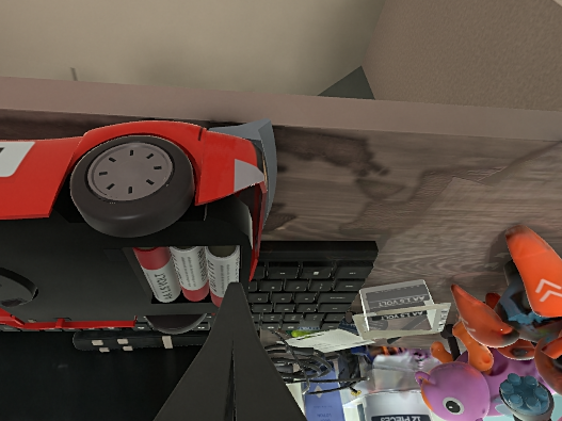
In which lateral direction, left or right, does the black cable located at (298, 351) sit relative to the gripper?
right
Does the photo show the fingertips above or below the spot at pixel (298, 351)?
above
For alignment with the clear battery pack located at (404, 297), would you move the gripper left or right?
right
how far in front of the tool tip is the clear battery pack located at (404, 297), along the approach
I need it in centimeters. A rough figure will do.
8 centimeters
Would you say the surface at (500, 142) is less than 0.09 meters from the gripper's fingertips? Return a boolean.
false
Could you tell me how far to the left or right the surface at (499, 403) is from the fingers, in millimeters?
256 millimeters right
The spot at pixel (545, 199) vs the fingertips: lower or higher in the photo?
higher
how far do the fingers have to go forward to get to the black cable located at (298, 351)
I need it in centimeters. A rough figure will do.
11 centimeters
